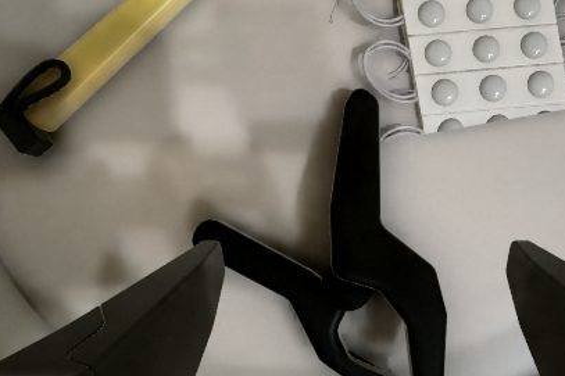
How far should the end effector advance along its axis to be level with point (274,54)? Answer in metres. approximately 0.153 metres
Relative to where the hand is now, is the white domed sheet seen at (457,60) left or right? right
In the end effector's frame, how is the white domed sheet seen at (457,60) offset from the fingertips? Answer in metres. right by 0.050 metres, up by 0.023 metres, forward by 0.146 metres
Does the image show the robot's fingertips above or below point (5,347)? above
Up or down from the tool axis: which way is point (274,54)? up
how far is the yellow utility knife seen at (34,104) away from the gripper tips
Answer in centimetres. approximately 20.3 centimetres
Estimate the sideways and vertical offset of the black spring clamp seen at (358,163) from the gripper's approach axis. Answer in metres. left by 0.001 metres, down by 0.015 metres
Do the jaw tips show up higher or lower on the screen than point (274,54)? lower
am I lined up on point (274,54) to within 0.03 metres no
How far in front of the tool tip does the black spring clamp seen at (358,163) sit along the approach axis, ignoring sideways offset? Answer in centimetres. approximately 10.0 centimetres
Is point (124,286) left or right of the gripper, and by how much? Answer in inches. left by 4.7 inches
